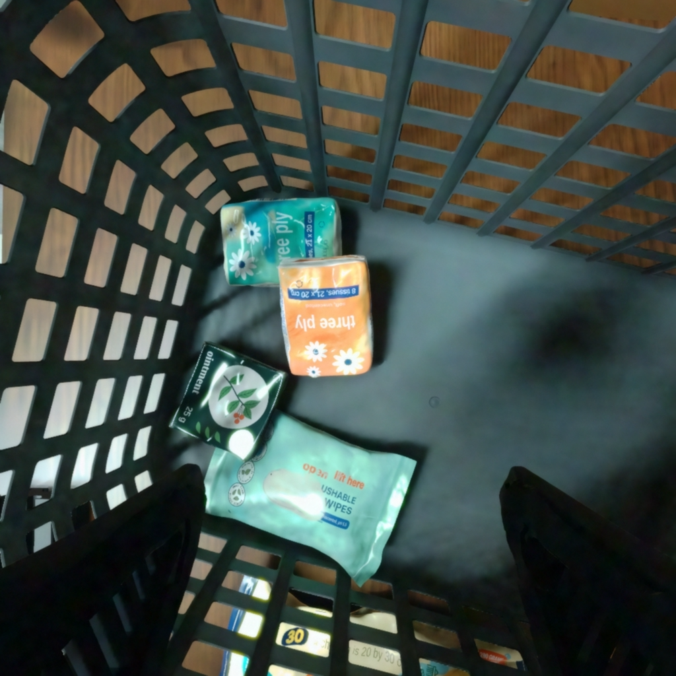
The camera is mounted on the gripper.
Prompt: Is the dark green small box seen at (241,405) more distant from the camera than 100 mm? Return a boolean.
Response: true

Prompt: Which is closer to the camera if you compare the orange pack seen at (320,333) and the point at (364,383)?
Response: the orange pack seen at (320,333)

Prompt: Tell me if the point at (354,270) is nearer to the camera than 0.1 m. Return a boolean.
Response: false

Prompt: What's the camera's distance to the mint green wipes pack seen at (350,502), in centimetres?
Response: around 22.2 cm

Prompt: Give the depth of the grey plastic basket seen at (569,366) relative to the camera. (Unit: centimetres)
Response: around 25.1 cm

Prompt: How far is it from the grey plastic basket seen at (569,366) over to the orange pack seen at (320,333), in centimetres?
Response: around 17.4 cm

